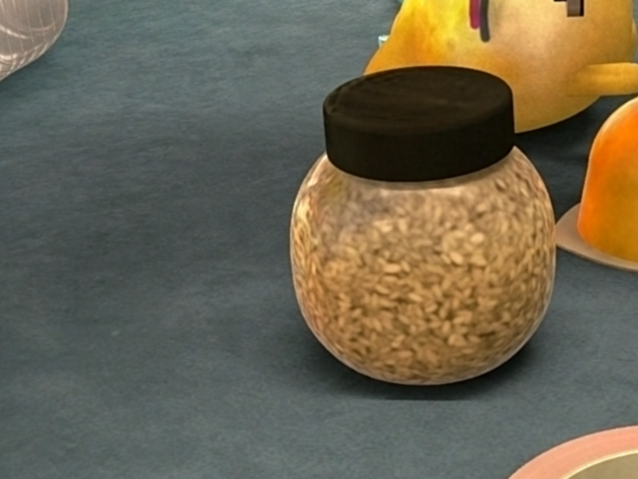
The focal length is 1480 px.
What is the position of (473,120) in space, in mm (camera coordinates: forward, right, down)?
(484, 51, -39)

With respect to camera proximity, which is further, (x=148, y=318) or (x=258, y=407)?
(x=148, y=318)

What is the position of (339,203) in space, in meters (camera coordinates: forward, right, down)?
(0.498, 0.007, -0.012)

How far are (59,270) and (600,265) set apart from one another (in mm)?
226

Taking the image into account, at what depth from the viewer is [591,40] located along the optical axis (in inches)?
26.78

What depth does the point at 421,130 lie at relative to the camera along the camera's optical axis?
480 mm

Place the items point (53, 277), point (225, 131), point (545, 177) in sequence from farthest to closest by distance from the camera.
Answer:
point (225, 131) > point (545, 177) > point (53, 277)

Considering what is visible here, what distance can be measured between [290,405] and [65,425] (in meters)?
0.078

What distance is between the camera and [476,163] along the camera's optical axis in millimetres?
490

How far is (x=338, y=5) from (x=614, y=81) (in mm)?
339

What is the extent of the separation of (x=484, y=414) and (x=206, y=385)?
10.1 centimetres

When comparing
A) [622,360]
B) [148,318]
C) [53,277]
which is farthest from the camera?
[53,277]

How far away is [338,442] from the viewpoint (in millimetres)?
493

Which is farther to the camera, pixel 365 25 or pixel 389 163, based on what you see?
pixel 365 25

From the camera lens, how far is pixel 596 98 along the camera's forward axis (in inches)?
28.22

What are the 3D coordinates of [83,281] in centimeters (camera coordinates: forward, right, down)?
(61.8, -9.8, 1.8)

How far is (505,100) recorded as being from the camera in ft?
1.631

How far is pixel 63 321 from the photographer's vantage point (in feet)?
1.923

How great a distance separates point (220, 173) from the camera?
0.719 metres

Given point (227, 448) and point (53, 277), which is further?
point (53, 277)

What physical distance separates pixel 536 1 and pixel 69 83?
1.011 feet

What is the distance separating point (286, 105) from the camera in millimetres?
804
